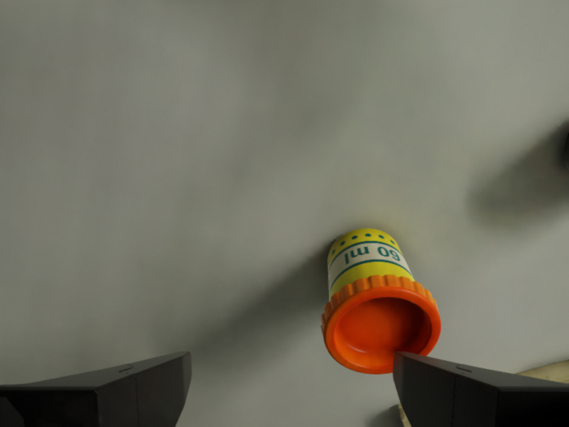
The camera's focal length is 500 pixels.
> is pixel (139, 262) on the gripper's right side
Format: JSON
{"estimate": false}
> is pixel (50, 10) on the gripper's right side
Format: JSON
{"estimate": false}
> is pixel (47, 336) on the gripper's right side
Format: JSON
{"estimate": false}
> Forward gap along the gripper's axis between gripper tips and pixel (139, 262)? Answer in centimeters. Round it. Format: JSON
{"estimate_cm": 8}
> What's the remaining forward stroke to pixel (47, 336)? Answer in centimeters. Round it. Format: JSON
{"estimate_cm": 10}
